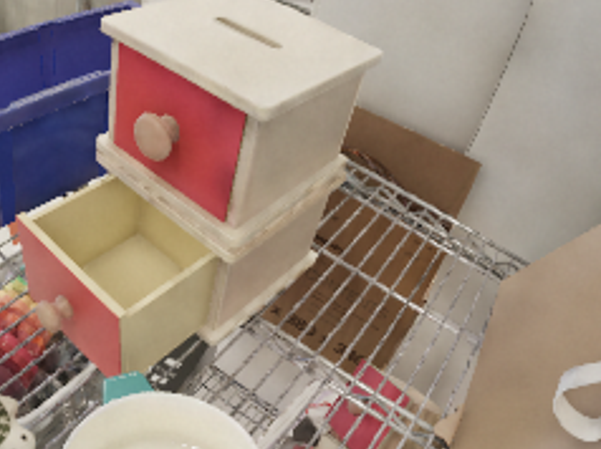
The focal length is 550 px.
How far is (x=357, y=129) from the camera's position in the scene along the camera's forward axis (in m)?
1.334

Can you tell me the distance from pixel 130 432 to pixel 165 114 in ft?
0.717

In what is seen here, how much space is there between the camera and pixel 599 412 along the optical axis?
0.297m

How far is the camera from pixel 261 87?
0.311 meters

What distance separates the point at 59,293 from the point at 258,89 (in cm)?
20.1

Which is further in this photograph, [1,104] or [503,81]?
[503,81]

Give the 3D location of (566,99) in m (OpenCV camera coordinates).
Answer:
(0.569, -0.261, 1.057)

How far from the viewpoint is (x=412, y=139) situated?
1287mm

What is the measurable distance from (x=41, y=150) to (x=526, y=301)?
1.532ft

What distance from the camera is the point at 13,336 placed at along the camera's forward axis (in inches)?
29.60

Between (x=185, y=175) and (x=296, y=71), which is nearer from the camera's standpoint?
(x=296, y=71)

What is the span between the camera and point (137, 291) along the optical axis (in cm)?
43.8

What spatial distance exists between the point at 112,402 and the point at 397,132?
3.597ft

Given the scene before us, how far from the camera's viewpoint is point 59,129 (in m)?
0.449

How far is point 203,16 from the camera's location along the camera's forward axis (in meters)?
0.373

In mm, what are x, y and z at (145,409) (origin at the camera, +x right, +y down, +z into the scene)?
(-100, 121, 334)

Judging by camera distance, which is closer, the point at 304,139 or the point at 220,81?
the point at 220,81
